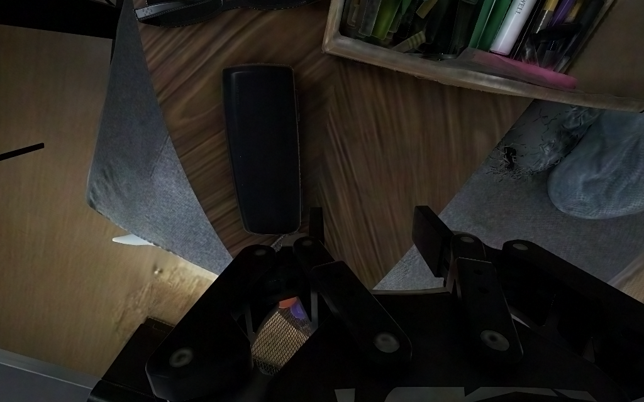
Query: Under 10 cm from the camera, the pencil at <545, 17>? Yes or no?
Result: no
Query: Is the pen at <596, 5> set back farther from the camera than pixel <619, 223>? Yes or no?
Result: no
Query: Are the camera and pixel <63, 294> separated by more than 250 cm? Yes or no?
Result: no
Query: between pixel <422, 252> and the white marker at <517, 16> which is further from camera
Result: That's the white marker at <517, 16>.
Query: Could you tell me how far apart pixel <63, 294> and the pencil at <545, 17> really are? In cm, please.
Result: I'd say 208.4 cm.
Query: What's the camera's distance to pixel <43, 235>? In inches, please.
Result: It's about 54.7 in away.
